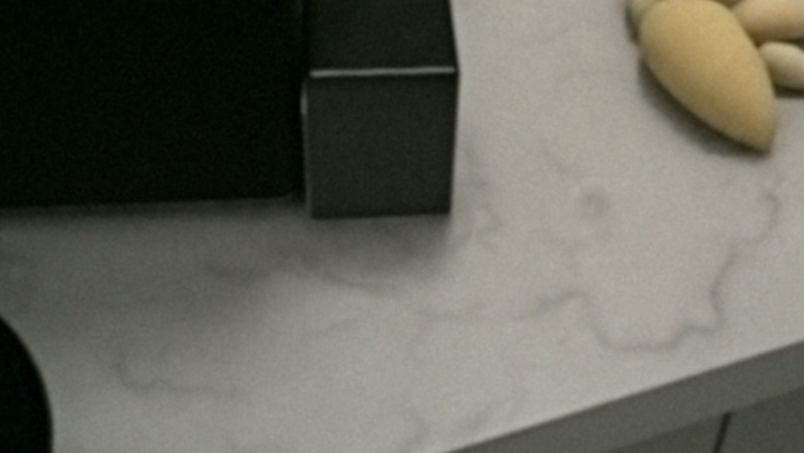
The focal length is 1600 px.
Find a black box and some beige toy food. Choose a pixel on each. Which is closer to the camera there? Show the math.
Black box: at (399, 130), depth ~ 59.2 cm
Beige toy food: at (728, 4), depth ~ 71.7 cm
Compare the depths: 59.2 < 71.7
Closer: black box
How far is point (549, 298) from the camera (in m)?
0.61
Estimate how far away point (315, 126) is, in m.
0.58
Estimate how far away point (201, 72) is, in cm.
55.8
